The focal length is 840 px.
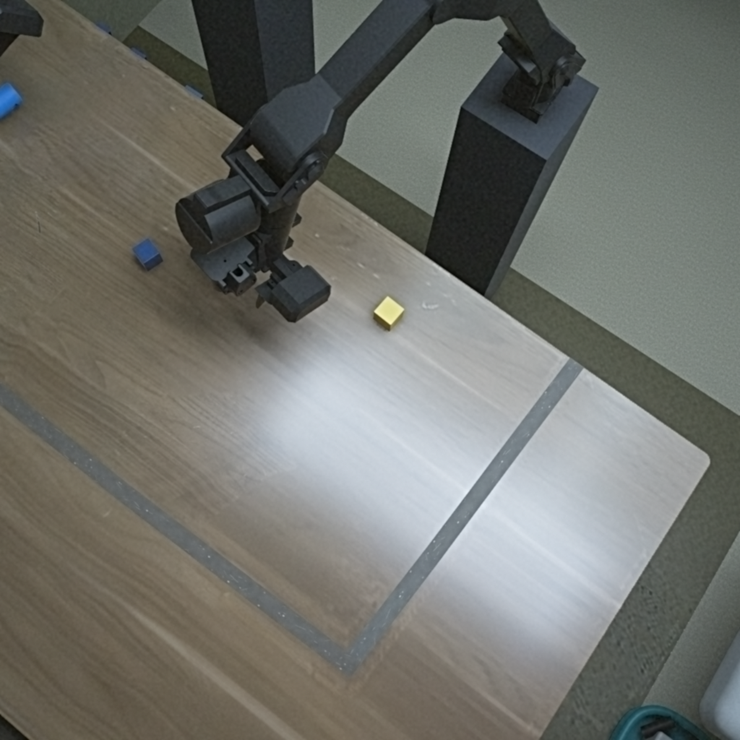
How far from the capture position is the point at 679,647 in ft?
5.485

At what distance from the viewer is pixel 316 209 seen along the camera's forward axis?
1095 mm

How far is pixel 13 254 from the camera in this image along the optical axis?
3.487 ft

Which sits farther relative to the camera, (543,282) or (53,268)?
(543,282)

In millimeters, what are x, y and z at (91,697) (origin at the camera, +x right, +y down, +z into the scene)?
(-307, 360, 923)

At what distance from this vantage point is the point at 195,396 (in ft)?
3.348

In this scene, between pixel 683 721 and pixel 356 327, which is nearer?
pixel 356 327

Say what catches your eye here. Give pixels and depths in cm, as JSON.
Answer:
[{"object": "blue cube", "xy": [152, 260], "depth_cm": 104.6}, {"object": "yellow block", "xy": [389, 307], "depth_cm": 103.2}]

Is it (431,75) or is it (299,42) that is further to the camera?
(431,75)

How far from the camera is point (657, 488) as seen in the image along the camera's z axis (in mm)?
1011

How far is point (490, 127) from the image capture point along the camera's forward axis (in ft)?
3.765

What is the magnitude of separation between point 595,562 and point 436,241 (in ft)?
2.441

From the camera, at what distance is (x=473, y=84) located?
2.013m

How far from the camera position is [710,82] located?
6.692 ft

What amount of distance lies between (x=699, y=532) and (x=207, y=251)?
1.332 metres

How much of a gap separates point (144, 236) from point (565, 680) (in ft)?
2.432

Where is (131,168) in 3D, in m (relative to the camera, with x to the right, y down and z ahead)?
(-0.313, -0.265, 1.102)

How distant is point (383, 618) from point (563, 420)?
32.2cm
